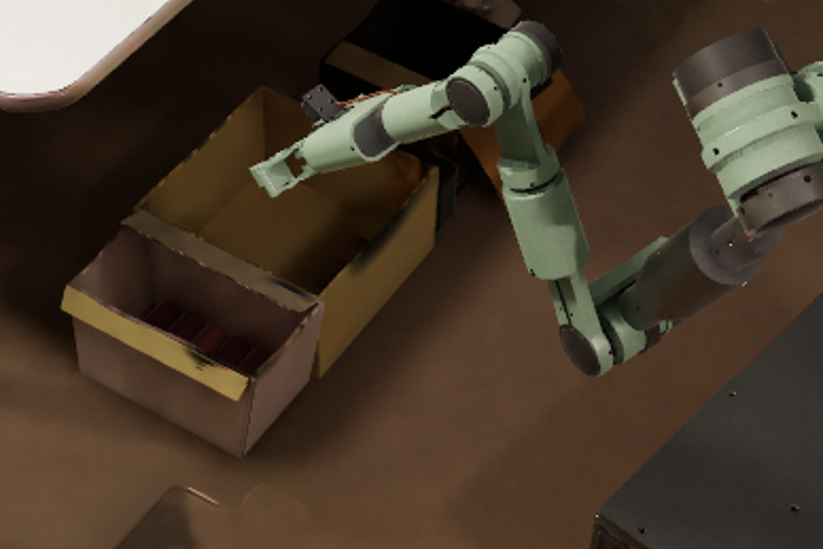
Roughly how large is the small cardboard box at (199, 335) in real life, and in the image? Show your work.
Real span ≈ 36.5 cm
Edges: (80, 272), (301, 389)
Span in the image = sqrt((301 - 80)^2 + (389 - 272)^2) = 250 px
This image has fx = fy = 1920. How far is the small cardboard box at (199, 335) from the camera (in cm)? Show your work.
Depth = focal length * real span / span in the image = 1920 * 36.5 / 250 = 280.3 cm
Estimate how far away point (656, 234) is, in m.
3.176
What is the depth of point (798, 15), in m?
3.588
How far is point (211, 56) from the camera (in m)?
3.393
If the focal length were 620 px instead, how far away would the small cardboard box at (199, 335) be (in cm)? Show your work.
Depth = focal length * real span / span in the image = 620 * 36.5 / 250 = 90.5 cm
